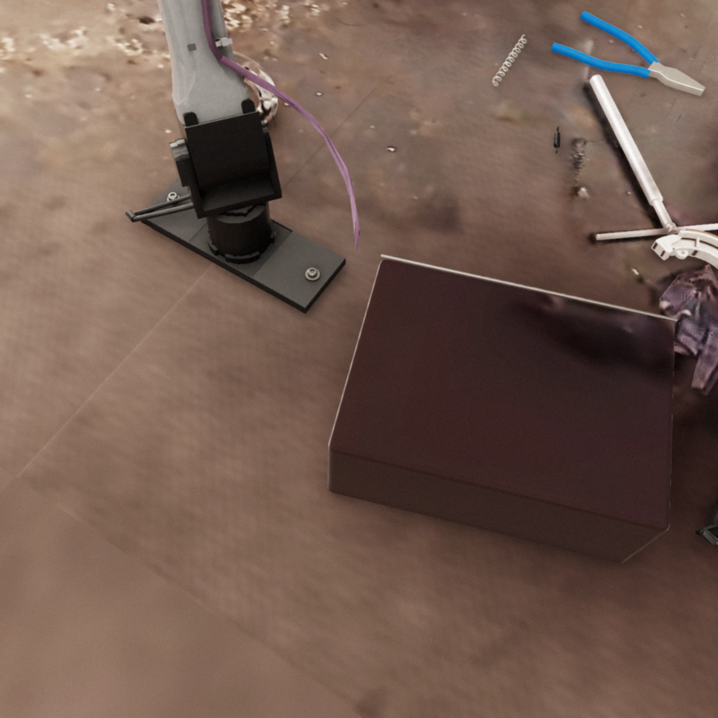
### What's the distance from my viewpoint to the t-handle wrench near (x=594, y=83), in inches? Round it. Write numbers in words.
thirty-six inches

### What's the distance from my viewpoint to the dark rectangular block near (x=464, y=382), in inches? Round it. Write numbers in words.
twenty-three inches

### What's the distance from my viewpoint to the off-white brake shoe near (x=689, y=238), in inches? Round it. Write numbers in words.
thirty-one inches

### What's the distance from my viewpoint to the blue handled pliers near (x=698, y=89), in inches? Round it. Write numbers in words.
thirty-six inches

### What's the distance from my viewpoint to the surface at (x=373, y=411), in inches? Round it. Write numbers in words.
twenty-three inches

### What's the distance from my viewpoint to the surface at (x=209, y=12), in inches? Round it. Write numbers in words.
twenty-three inches

